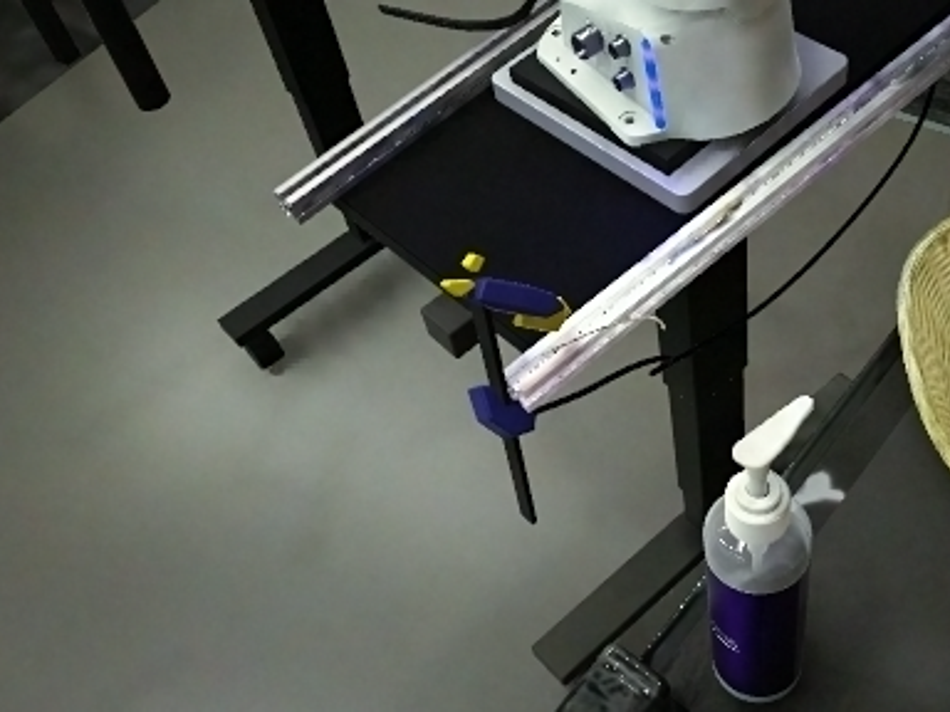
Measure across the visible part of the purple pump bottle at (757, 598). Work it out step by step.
Physical size ≈ 4.5 cm
Opposite edges: (708, 598), (808, 598)
Size in the image = 808 - 708 = 100 px
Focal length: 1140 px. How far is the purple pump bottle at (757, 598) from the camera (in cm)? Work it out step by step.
Depth = focal length × physical size / size in the image = 1140 × 4.5 / 100 = 51.3 cm
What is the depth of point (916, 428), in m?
0.681
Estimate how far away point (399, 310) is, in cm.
190.5
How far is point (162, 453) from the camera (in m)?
1.788
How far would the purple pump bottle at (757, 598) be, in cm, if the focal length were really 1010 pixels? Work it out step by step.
Depth = focal length × physical size / size in the image = 1010 × 4.5 / 100 = 45.5 cm
